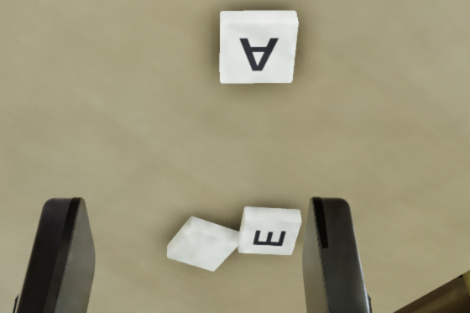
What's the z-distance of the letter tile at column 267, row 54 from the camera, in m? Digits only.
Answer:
0.152
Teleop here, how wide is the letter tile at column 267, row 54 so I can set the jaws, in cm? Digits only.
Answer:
1.9
